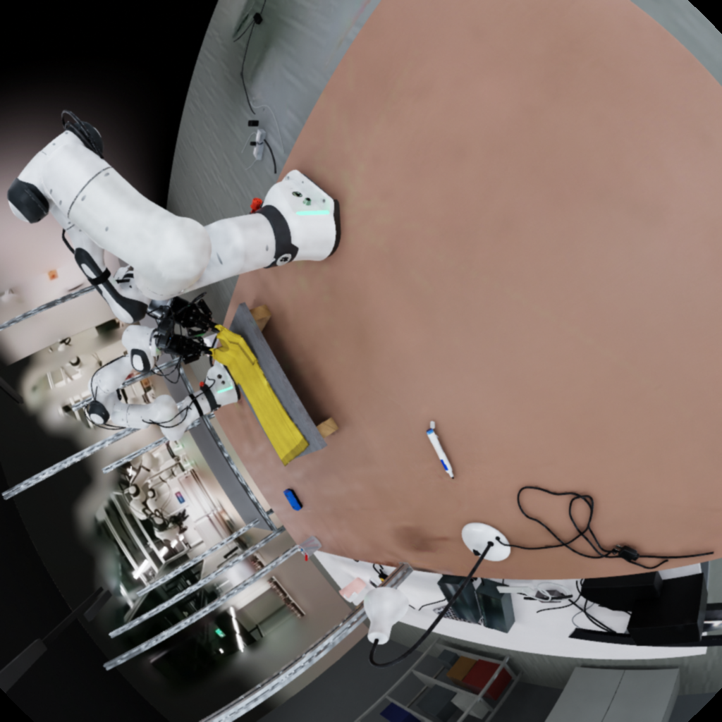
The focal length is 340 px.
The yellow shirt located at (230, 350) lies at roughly 107 cm from the camera.
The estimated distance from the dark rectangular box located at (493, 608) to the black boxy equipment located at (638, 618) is 51 cm.
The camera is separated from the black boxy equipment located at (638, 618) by 40 cm.
